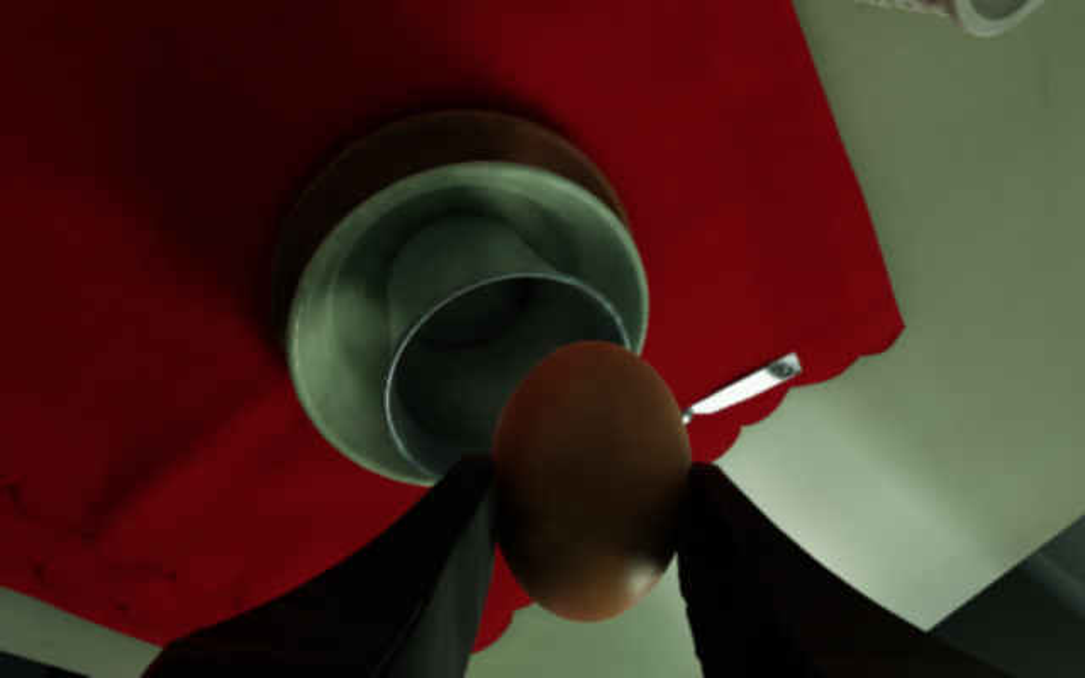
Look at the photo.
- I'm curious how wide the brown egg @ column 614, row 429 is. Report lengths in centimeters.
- Approximately 3.5 cm.
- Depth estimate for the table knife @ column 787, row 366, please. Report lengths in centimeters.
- Close to 34.7 cm.
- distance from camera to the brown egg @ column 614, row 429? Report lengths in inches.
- Roughly 4.2 in from the viewpoint.
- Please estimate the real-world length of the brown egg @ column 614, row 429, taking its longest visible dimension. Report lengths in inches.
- Looks like 2.1 in.
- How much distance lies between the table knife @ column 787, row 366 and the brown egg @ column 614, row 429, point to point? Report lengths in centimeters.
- Around 27.2 cm.
